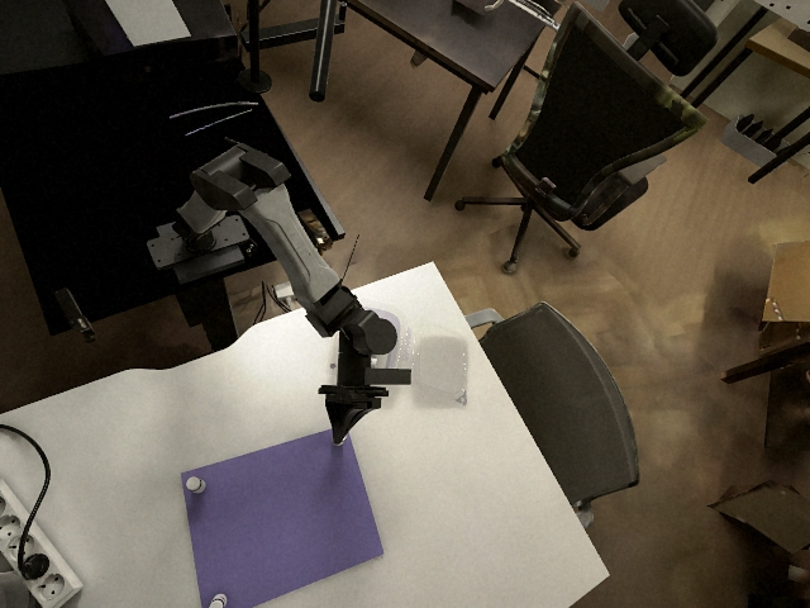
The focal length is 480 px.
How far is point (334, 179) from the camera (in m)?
2.193
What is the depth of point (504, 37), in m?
1.747
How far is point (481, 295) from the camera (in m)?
2.118
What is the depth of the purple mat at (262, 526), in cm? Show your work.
True size ≈ 32.9 cm
Opposite edges: (192, 547), (368, 495)
Size in pixels = √((368 − 192)² + (547 − 495)²) = 184 px
Distance = focal length × true size / size in pixels = 480 × 32.9 / 184 = 85.8 cm
